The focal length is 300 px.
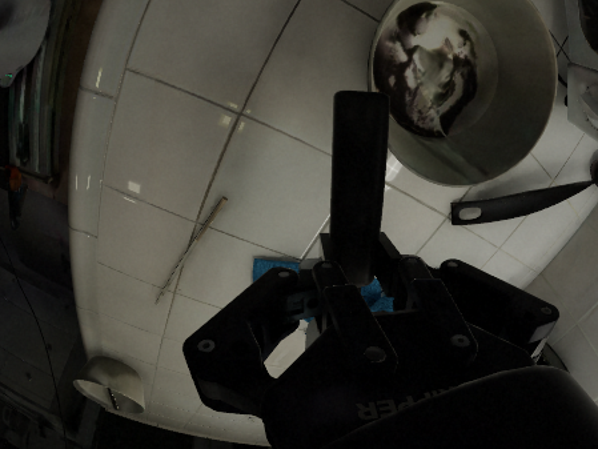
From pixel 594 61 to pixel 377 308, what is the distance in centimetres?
31.7

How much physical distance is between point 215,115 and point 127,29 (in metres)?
0.102

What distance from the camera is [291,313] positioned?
118 millimetres

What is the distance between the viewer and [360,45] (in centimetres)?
18.4

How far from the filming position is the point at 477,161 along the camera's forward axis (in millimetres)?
189

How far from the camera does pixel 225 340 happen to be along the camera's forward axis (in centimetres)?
8.0

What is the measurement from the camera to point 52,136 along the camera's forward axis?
0.320m

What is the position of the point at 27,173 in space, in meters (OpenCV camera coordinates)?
(-0.417, -0.072, 0.313)

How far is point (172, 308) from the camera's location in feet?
1.111

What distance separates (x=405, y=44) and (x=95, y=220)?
0.327 m

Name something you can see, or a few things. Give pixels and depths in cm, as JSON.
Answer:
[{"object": "bowl", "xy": [461, 92], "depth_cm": 20.0}, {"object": "wooden chopstick", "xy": [211, 219], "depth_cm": 26.0}, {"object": "black serving spoon", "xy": [521, 203], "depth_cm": 24.0}]

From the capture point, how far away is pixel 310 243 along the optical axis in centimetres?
28.7

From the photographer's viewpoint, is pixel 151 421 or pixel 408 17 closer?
pixel 408 17

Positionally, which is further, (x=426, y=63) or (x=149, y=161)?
(x=149, y=161)

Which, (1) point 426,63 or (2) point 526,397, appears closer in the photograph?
(2) point 526,397

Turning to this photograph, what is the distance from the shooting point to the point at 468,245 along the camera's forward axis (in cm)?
30.4

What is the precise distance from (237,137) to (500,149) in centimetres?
20.5

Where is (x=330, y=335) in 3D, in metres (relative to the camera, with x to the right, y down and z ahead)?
(0.010, 0.034, 0.086)
